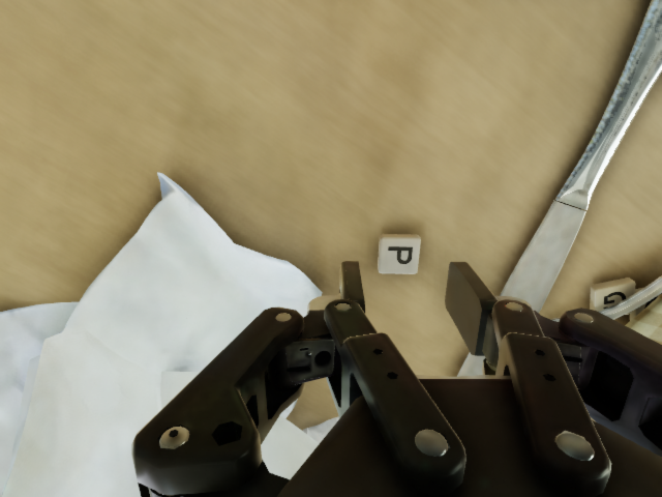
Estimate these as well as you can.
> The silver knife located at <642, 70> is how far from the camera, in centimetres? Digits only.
15.3
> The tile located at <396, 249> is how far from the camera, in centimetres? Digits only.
18.3
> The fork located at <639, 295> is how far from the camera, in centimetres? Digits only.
18.3
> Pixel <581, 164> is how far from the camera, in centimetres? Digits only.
16.7
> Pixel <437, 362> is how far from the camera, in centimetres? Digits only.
21.2
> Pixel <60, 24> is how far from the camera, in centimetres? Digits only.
15.4
